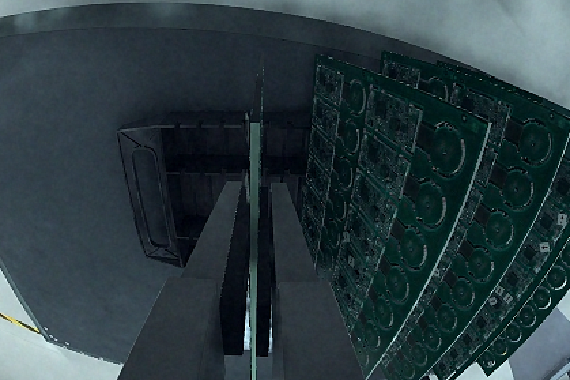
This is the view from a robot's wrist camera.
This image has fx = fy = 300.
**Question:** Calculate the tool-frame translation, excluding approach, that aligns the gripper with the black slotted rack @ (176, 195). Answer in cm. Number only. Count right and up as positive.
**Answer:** [-7.0, -6.0]

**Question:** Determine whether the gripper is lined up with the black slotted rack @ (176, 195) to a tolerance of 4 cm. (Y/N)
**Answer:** N

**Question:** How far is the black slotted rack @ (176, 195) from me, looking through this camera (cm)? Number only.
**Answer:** 24.0

